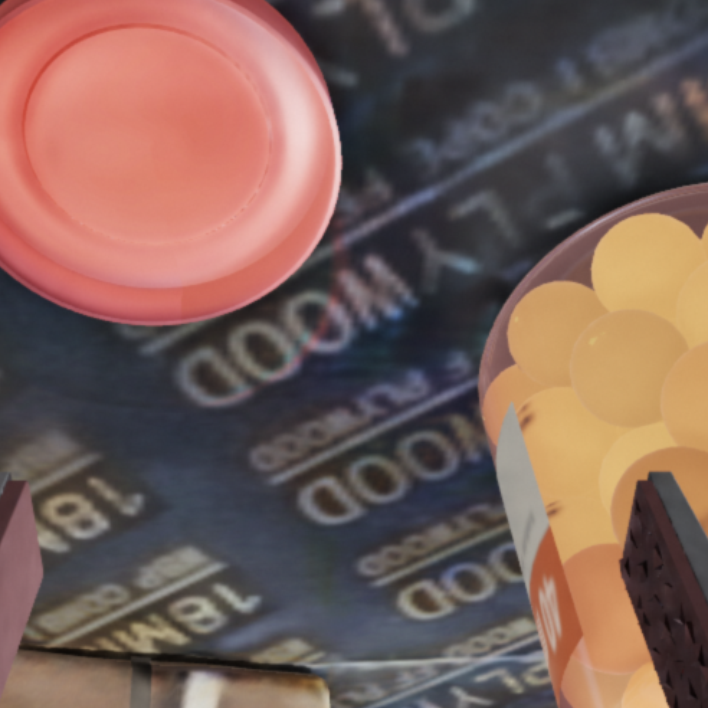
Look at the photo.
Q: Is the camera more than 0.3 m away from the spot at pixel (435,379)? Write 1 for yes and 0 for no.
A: 1
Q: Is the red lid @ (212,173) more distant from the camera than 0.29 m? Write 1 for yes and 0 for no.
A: 1
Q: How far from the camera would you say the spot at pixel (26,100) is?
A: 0.348 m, roughly.
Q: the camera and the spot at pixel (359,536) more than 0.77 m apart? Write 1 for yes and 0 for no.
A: 0
